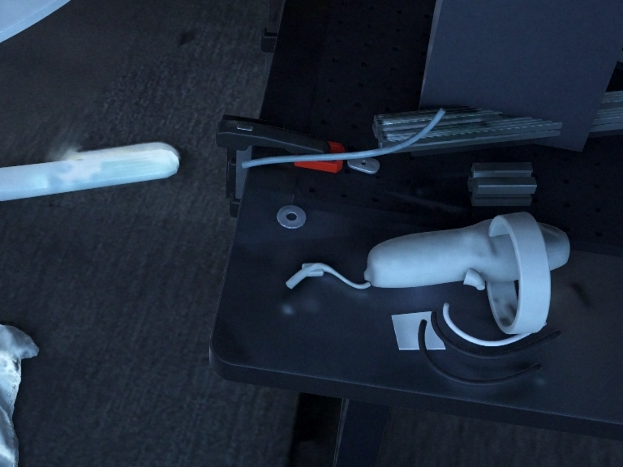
[INFO] real distance point (x=527, y=257) to the hand controller located at (x=539, y=252): 1.0cm
[INFO] front-most of point (x=294, y=0), the washer located at (x=290, y=208): the washer located at (x=290, y=208)
[INFO] depth reading for the hand controller located at (x=539, y=252): 80.5cm
[INFO] point (x=279, y=257) distance to camera: 89.3cm
